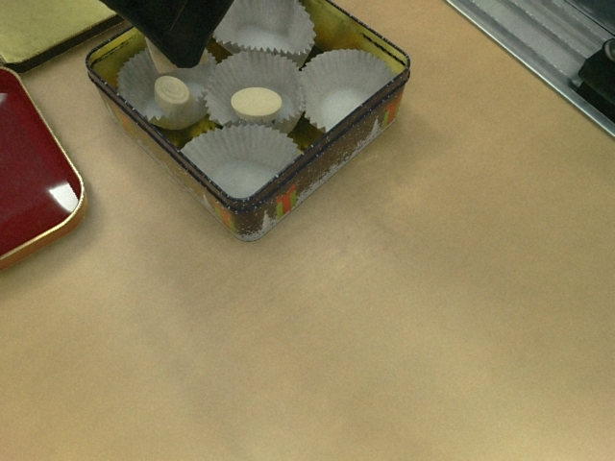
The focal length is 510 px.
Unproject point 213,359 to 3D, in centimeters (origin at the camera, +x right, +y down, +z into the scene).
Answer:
(-5.9, 8.1, 31.8)

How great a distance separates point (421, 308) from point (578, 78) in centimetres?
25.4

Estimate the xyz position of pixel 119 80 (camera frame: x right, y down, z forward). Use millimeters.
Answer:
(-139, -111, 377)

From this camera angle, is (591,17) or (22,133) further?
(591,17)

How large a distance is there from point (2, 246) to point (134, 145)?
11.5 cm

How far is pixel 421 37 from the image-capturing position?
44.5 cm

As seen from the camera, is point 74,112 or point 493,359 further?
point 74,112

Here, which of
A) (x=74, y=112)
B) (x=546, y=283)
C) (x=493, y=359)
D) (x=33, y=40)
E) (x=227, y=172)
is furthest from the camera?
(x=33, y=40)

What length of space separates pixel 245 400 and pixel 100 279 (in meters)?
0.128

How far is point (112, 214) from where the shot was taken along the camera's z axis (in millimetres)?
363

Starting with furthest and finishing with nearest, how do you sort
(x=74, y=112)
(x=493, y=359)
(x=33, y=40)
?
(x=33, y=40)
(x=74, y=112)
(x=493, y=359)

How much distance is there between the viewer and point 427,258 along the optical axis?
0.351m

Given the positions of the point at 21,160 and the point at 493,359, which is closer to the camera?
the point at 493,359

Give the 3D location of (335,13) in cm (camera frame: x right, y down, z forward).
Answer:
(2.2, -16.6, 38.9)

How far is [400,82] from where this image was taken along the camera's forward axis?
0.357m

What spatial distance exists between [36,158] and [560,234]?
1.264 feet

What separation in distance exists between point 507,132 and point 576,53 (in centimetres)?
12.2

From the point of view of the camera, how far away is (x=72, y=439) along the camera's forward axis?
0.297 metres

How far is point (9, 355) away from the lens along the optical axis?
1.044 ft

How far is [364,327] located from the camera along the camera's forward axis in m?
0.329

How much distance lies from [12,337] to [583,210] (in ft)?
1.308

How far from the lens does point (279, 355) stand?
320 mm

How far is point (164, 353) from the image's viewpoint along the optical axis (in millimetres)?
320
